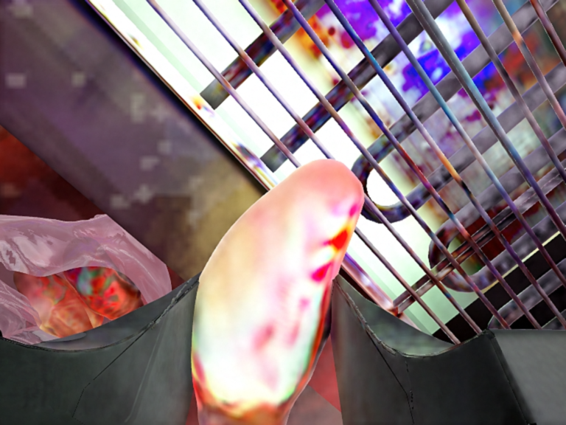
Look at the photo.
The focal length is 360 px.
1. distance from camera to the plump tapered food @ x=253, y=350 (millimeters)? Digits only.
111
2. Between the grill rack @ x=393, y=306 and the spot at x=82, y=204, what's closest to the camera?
grill rack @ x=393, y=306
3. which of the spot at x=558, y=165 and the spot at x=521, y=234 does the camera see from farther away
spot at x=521, y=234
